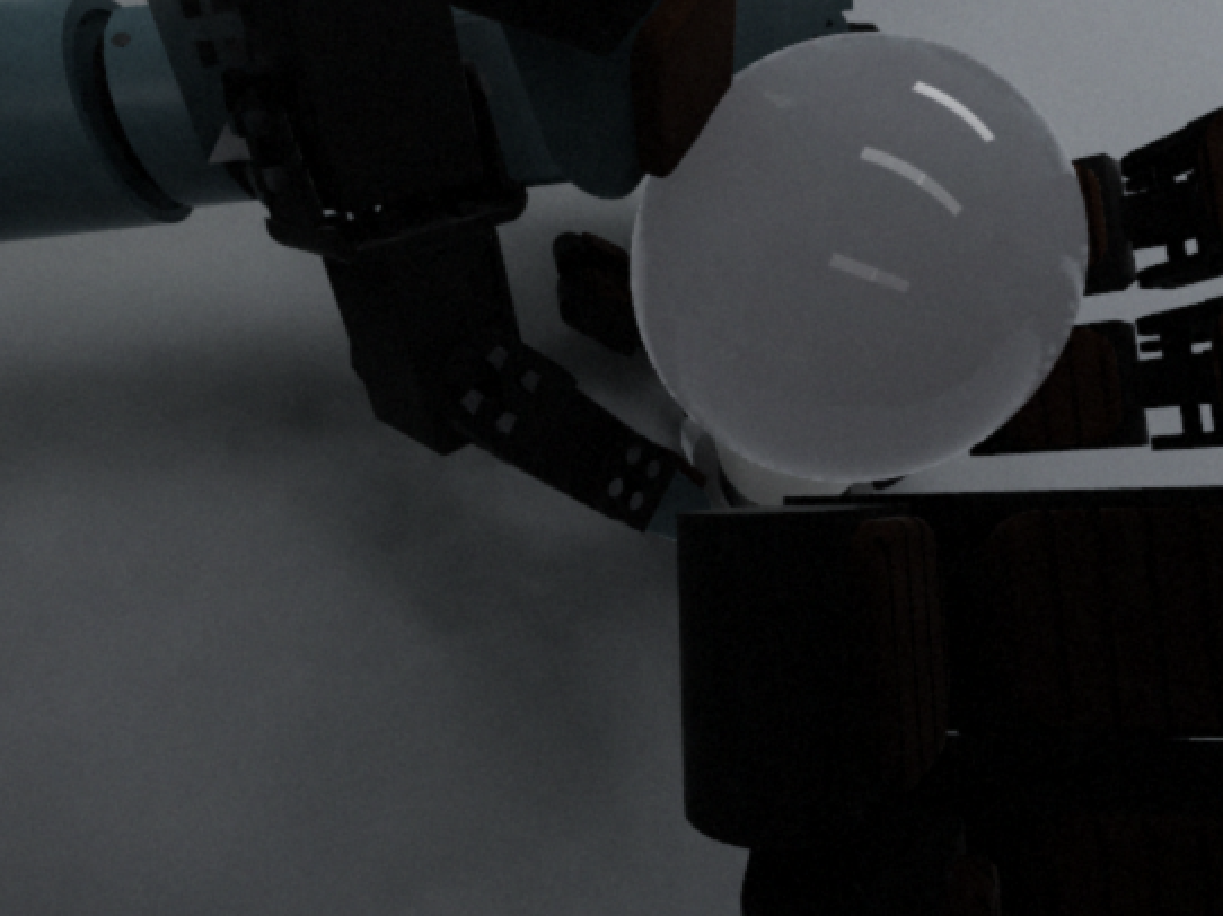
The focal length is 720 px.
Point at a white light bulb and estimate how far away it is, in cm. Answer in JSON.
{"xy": [919, 210], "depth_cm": 7.4}
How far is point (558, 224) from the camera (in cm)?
27.5
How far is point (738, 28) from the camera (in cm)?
12.9
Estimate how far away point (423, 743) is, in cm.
18.6
